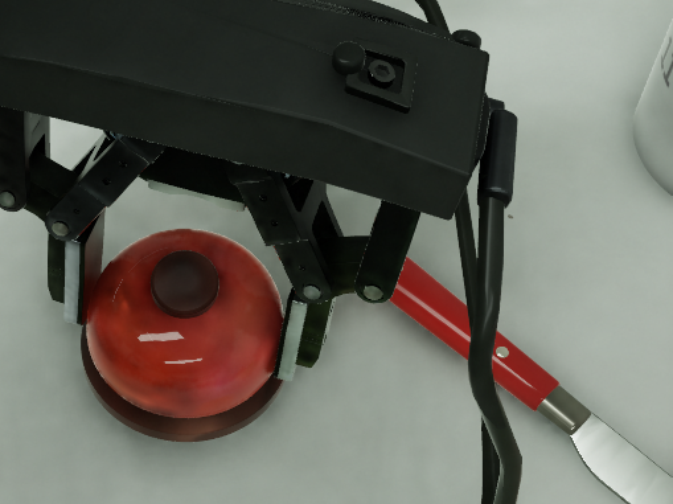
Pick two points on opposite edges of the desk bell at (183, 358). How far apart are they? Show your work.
Physical size ~ 7.0 cm
Endpoints: (183, 228), (183, 441)
Size in pixels = 441 - 228 = 213 px
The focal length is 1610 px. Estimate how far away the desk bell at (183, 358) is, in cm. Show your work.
Depth = focal length * physical size / size in pixels = 1610 * 7.0 / 213 = 52.9 cm
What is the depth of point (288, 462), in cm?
55.5
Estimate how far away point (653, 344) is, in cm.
58.5
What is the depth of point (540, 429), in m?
0.56
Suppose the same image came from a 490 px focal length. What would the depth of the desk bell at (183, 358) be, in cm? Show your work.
Depth = focal length * physical size / size in pixels = 490 * 7.0 / 213 = 16.1 cm
